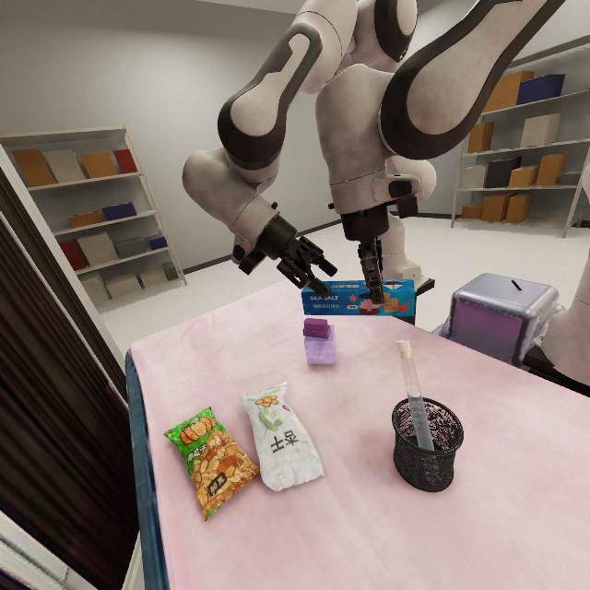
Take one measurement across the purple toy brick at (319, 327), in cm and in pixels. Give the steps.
True size: about 6.3 cm
Edges: (304, 326), (330, 329)
Apparent size = sqrt((330 - 304)^2 + (329 - 326)^2) = 26 px
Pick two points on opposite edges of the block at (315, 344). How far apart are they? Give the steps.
True size: about 7.8 cm
Edges: (304, 344), (336, 344)
Apparent size = 336 - 304 = 32 px
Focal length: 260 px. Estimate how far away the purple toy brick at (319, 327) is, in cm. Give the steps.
Distance = focal length * true size / apparent size = 260 * 6.3 / 26 = 63.0 cm
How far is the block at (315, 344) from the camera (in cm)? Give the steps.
Distance = focal length * true size / apparent size = 260 * 7.8 / 32 = 63.4 cm
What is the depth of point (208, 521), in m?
0.381
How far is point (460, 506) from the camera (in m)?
0.353
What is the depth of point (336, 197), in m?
0.408
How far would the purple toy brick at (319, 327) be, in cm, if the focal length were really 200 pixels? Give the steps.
Distance = focal length * true size / apparent size = 200 * 6.3 / 26 = 48.5 cm
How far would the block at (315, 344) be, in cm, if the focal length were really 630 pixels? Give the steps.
Distance = focal length * true size / apparent size = 630 * 7.8 / 32 = 153.6 cm
